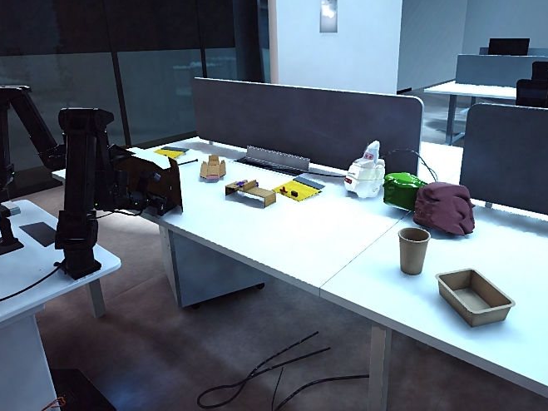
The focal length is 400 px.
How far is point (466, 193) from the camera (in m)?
1.184
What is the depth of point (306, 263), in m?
1.018
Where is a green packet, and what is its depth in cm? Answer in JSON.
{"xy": [401, 190], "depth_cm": 125.4}
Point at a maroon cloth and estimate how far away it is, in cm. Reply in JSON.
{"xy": [447, 203], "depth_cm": 116.0}
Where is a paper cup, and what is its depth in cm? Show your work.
Position in the image: (416, 250)
Opposite edges: (414, 227), (414, 275)
Span in the image = 275 - 227 = 48 px
Actual span: about 11.5 cm
Distance = focal length * actual span / span in the image = 400 * 11.5 / 48 = 95.8 cm
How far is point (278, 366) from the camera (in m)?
1.649
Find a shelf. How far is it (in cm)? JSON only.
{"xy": [271, 198], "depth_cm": 136.4}
